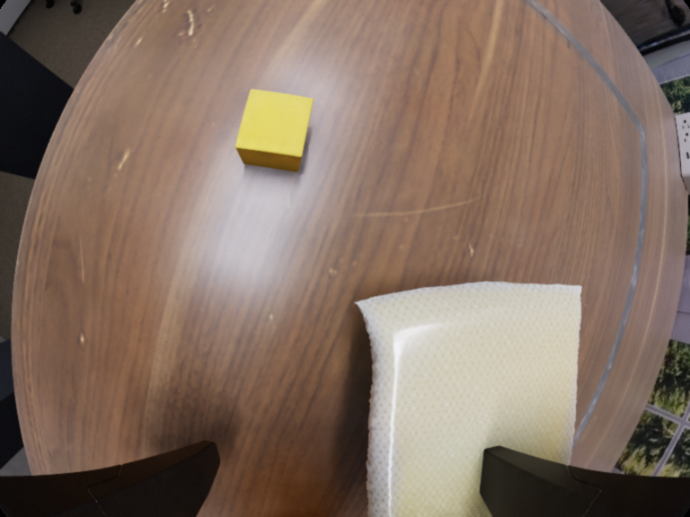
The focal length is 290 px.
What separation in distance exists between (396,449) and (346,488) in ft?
0.362

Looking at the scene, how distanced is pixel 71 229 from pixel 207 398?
109mm

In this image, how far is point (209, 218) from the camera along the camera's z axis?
117 millimetres

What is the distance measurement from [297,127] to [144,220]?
0.263ft

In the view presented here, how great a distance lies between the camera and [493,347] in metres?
0.078

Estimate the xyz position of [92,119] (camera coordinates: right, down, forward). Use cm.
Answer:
(-12.9, -7.1, 9.9)

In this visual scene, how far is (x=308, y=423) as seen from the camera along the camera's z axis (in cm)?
13.1

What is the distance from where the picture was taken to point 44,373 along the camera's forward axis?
9.7 centimetres

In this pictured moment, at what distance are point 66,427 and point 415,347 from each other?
0.684 feet

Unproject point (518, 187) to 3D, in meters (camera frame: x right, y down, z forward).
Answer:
(0.103, -0.042, 0.150)

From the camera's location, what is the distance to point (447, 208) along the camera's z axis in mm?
140

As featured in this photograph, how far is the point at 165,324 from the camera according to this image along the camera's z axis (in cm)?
11.5

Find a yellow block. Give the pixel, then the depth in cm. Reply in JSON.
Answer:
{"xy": [268, 112], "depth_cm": 9.5}

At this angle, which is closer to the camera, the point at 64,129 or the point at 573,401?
the point at 573,401

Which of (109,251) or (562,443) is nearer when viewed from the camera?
(562,443)

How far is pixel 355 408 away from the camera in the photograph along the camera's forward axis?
0.447 ft

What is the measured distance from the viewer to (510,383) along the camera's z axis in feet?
0.249

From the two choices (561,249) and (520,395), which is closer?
(520,395)
